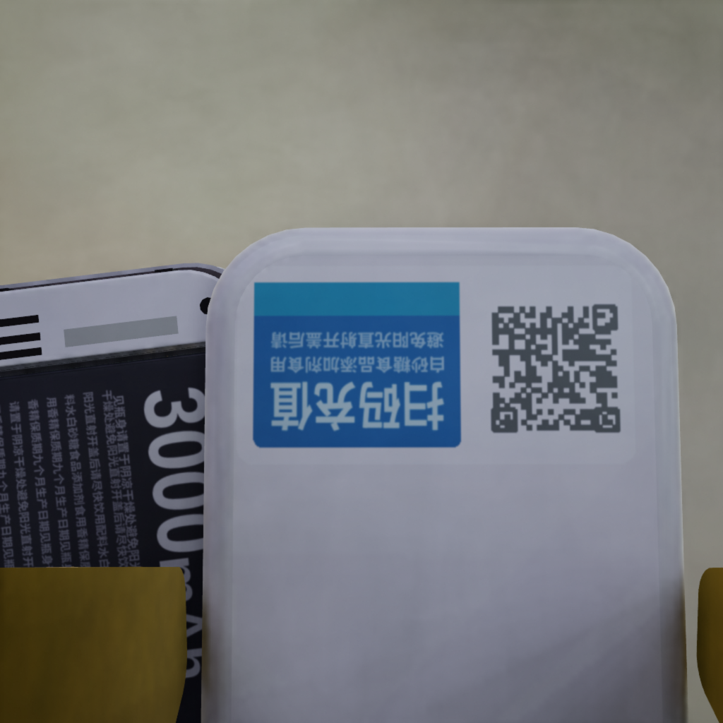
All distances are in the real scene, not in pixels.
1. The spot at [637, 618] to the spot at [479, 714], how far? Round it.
2 centimeters
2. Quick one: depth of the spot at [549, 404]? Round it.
9 centimeters
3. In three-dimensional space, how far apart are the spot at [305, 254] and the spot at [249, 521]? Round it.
3 centimeters
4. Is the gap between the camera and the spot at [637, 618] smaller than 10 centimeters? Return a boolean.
true
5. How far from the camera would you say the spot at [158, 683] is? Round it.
7 centimeters
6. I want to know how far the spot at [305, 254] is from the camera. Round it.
9 centimeters
